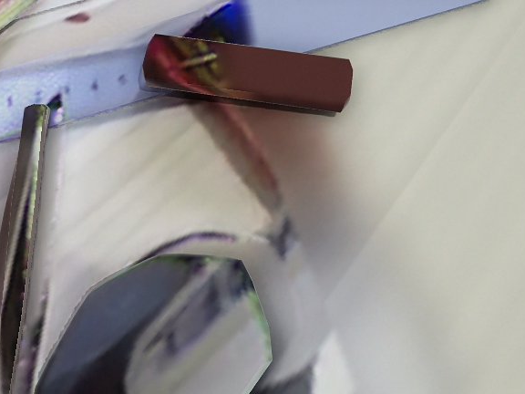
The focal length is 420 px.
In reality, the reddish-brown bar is 1.8cm wide.
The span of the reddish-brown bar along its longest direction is 7.0cm.
